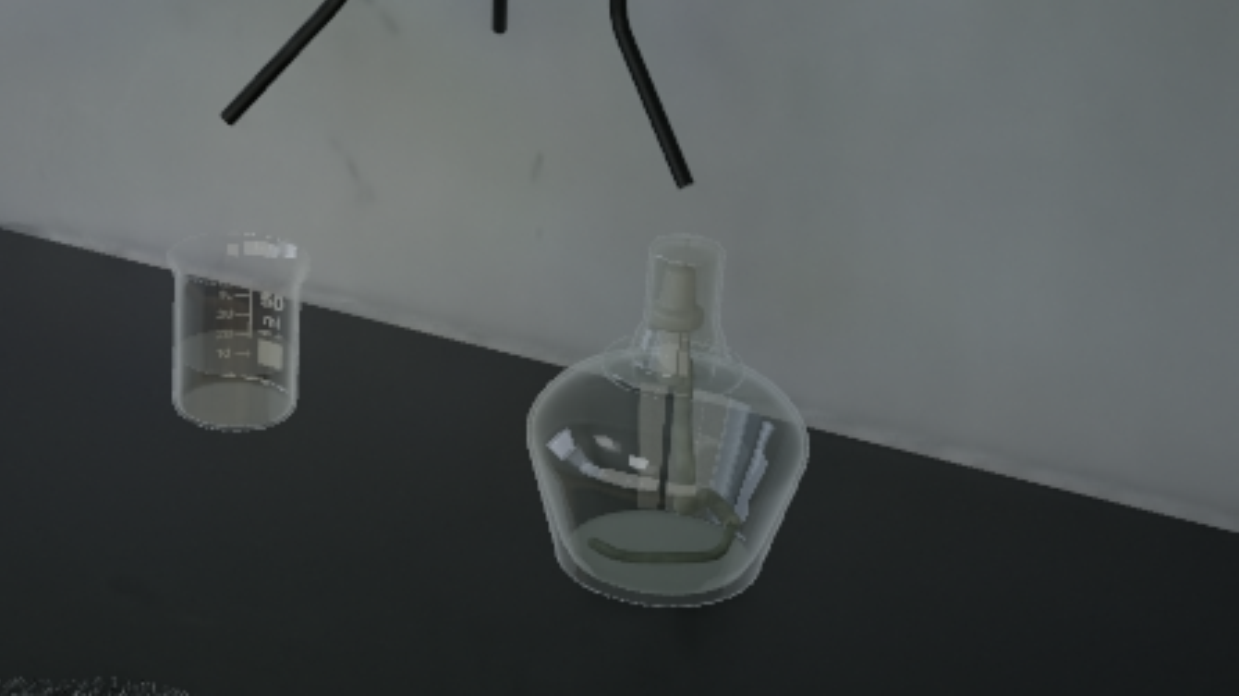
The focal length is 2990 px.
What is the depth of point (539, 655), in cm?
94.3
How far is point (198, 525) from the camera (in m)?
1.018
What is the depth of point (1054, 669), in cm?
94.6
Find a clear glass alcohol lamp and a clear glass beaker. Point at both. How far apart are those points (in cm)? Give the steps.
Clear glass alcohol lamp: pixel (710, 492), depth ≈ 94.6 cm
Clear glass beaker: pixel (259, 286), depth ≈ 106.3 cm
Difference across the image ≈ 15.9 cm
Depth difference = 106.3 − 94.6 = 11.7 cm
Straight-line distance = √(difference across the image² + depth difference²) = √(15.9² + 11.7²) = 19.7 cm
